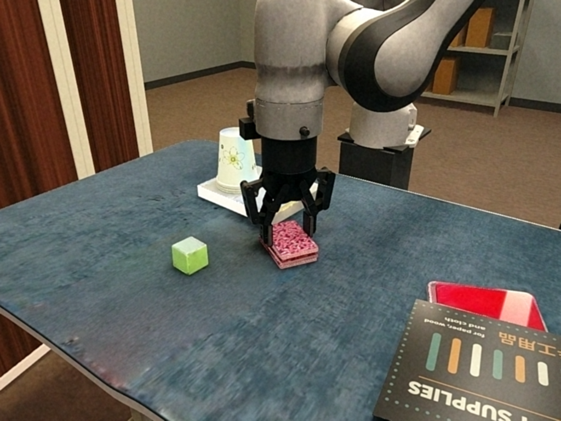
Q1. How much distance lies between the point at (3, 231) and the white book @ (224, 199), point to point? Tell me briefly.
A1. I get 360 mm.

Q2. what's the gap in depth from the point at (481, 367) to the card packet @ (288, 243)
Tell me briefly.
A2. Estimated 216 mm.

Q3. How much distance separates the camera from the point at (9, 335)? Tell me briefly.
A3. Maybe 1302 mm.

Q4. Tell me the distance from the camera to the white book @ (224, 199). Tell me briefly.
A4. It's 796 mm away.

Q5. Is the camera more than 700 mm away from the point at (525, 364)?
A5. no

